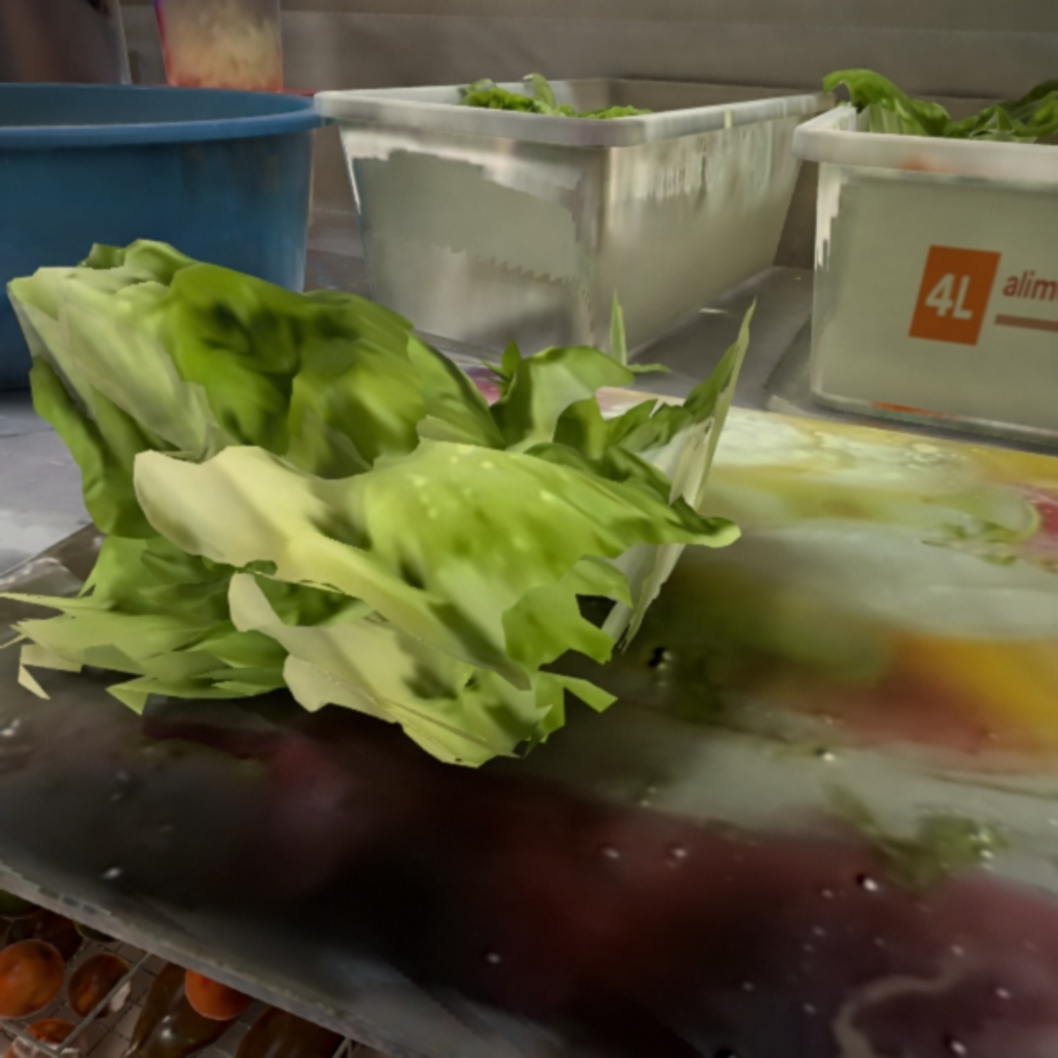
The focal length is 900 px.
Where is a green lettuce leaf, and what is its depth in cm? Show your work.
Location: (533, 414)
Opposite edges: (504, 439), (730, 404)
Size in pixels = sqrt((730 - 504)^2 + (439 - 404)^2) = 229 px
Actual size: about 6.5 cm
Depth = focal length * actual size / size in pixels = 900 * 6.5 / 229 = 25.5 cm
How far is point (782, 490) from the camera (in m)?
0.322
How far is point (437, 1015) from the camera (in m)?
0.147
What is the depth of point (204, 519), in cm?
16.3
